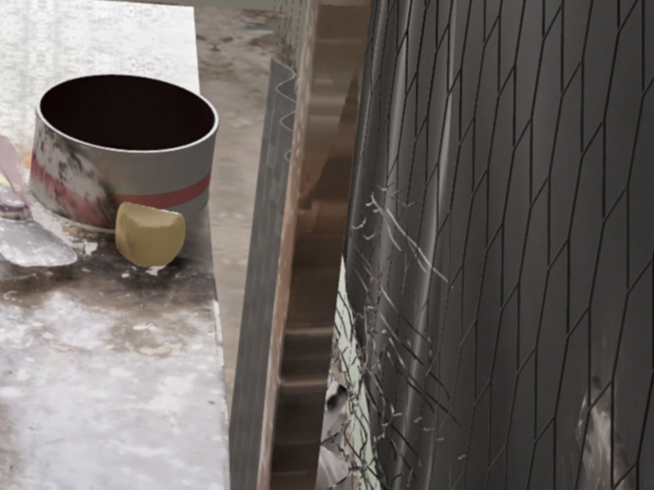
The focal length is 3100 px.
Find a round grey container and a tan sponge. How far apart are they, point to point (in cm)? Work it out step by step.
Round grey container: pixel (75, 171), depth ≈ 280.4 cm
Tan sponge: pixel (150, 234), depth ≈ 273.9 cm
Difference across the image ≈ 9.0 cm
Depth difference = 280.4 − 273.9 = 6.5 cm
Straight-line distance = √(difference across the image² + depth difference²) = √(9.0² + 6.5²) = 11.1 cm
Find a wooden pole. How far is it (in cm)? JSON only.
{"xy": [341, 63], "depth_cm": 211.0}
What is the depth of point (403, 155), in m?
4.156
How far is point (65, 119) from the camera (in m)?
2.927
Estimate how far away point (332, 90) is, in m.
2.118
